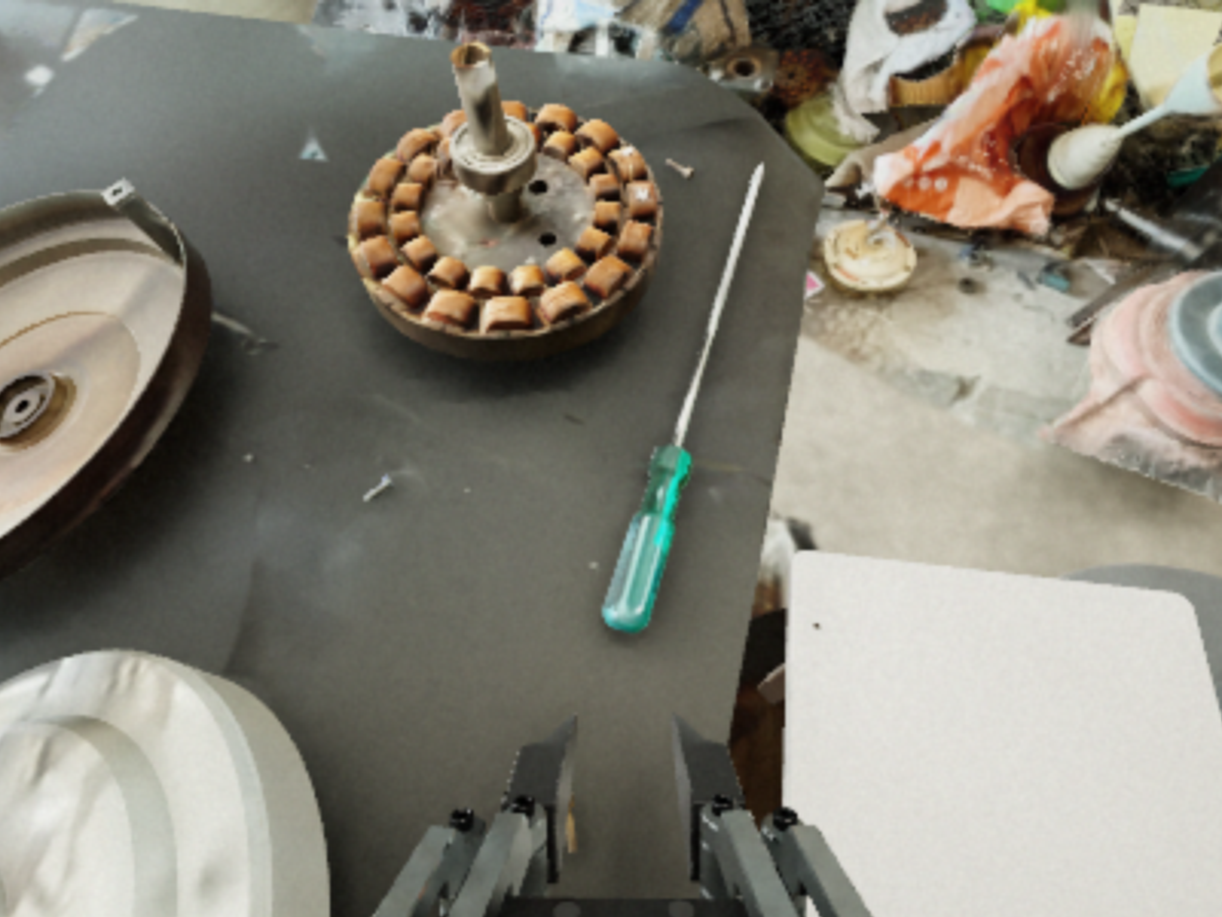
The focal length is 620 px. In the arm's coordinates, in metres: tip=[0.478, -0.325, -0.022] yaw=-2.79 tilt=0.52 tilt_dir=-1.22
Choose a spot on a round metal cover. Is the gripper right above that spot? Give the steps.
Round metal cover: at (13, 365)
Spot straight below the gripper: (625, 727)
Gap right in the picture ~ -0.292 m
Gap up in the picture ~ 0.162 m
Picture right, in the arm's axes = (cos(yaw), sin(yaw)) = (cos(-2.79), sin(-2.79)) = (-0.939, -0.344)
Picture up, in the arm's axes = (-sin(yaw), cos(yaw)) = (0.344, -0.939)
Move = gap right * picture right + gap up * picture up = -0.292 * (-0.939, -0.344) + 0.162 * (0.344, -0.939) = (0.330, -0.052) m
New position = tip + move = (0.478, -0.325) + (0.330, -0.052) = (0.808, -0.377) m
Length of the move = sqrt(0.330**2 + (-0.052)**2) = 0.334 m
Lined up (within 0.02 m)? 0.334 >= 0.02, so no
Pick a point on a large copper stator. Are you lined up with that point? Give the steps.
Large copper stator: at (462, 227)
Spot straight below the gripper: (625, 727)
Gap right in the picture ~ -0.074 m
Gap up in the picture ~ 0.213 m
Picture right, in the arm's axes = (cos(yaw), sin(yaw)) = (cos(-2.79), sin(-2.79)) = (-0.939, -0.344)
Picture up, in the arm's axes = (-sin(yaw), cos(yaw)) = (0.344, -0.939)
Move = gap right * picture right + gap up * picture up = -0.074 * (-0.939, -0.344) + 0.213 * (0.344, -0.939) = (0.143, -0.175) m
New position = tip + move = (0.478, -0.325) + (0.143, -0.175) = (0.621, -0.500) m
Length of the move = sqrt(0.143**2 + (-0.175)**2) = 0.226 m
Lined up (within 0.02 m)? 0.226 >= 0.02, so no
